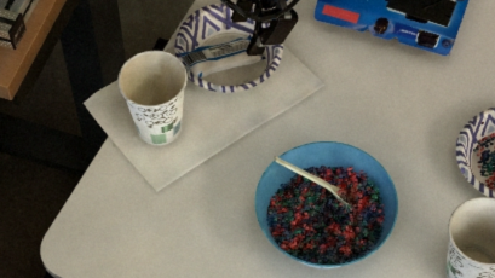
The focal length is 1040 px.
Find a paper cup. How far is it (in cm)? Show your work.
Pixel: (143, 82)
Edges: (152, 50), (152, 144)
Size in pixels = 144 − 50 = 94 px
Real size ≈ 13.2 cm
Depth = focal length × real size ÷ size in pixels = 1040 × 13.2 ÷ 94 = 146.0 cm
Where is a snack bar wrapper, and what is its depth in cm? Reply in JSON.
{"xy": [214, 61], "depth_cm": 143.8}
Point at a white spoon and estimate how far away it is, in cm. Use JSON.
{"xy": [335, 189], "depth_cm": 133.3}
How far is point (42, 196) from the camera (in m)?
2.259
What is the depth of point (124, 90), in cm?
135.3
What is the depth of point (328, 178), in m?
1.337
